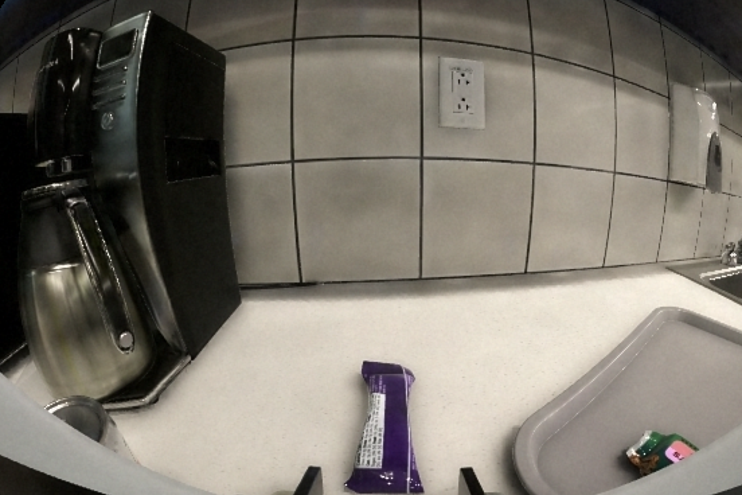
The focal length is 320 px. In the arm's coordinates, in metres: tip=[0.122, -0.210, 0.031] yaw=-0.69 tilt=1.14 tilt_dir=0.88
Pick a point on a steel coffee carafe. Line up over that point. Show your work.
Steel coffee carafe: pixel (88, 310)
Where the gripper would land: (390, 490)
Error right in the picture ≈ -0.257 m
Error up in the picture ≈ 0.042 m
Picture right, in the arm's axes = (cos(yaw), sin(yaw)) = (cos(-0.69), sin(-0.69)) = (0.771, -0.637)
Picture up, in the arm's axes = (-sin(yaw), cos(yaw)) = (0.637, 0.771)
Move = error right × picture right + error up × picture up = -0.257 × (0.771, -0.637) + 0.042 × (0.637, 0.771) = (-0.171, 0.196) m
New position = tip + move = (0.122, -0.210) + (-0.171, 0.196) = (-0.049, -0.014) m
Length of the move = √((-0.171)² + 0.196²) = 0.260 m
Lined up before moving (within 0.02 m)? 0.260 ≥ 0.02, so no
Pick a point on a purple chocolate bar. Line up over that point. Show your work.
Purple chocolate bar: pixel (394, 444)
Where the gripper would land: (390, 490)
Error right in the picture ≈ 0.002 m
Error up in the picture ≈ 0.031 m
Picture right, in the arm's axes = (cos(yaw), sin(yaw)) = (cos(-0.69), sin(-0.69)) = (0.771, -0.637)
Picture up, in the arm's axes = (-sin(yaw), cos(yaw)) = (0.637, 0.771)
Move = error right × picture right + error up × picture up = 0.002 × (0.771, -0.637) + 0.031 × (0.637, 0.771) = (0.021, 0.023) m
New position = tip + move = (0.122, -0.210) + (0.021, 0.023) = (0.143, -0.187) m
Length of the move = √(0.021² + 0.023²) = 0.031 m
Lined up before moving (within 0.02 m)? 0.031 ≥ 0.02, so no
